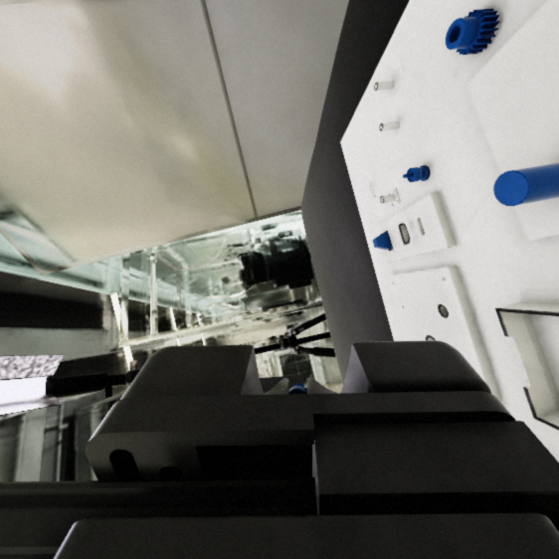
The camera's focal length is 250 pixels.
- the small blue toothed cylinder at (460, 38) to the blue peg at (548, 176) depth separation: 28 mm
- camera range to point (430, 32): 156 mm
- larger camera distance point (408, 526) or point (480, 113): Point (480, 113)
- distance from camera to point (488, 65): 117 mm
